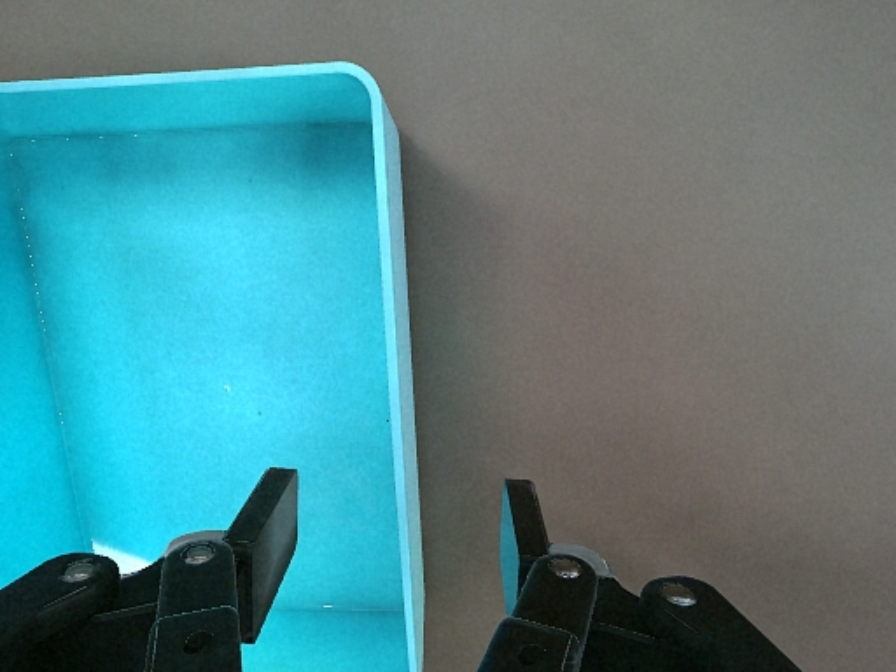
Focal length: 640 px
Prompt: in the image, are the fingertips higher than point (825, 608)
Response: yes

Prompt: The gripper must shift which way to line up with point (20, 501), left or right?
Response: left

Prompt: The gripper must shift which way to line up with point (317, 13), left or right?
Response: left

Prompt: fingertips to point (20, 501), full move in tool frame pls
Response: 0.233 m left, then 0.091 m down, then 0.185 m forward

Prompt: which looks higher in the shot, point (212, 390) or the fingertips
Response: point (212, 390)

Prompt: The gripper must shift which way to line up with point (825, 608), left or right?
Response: right

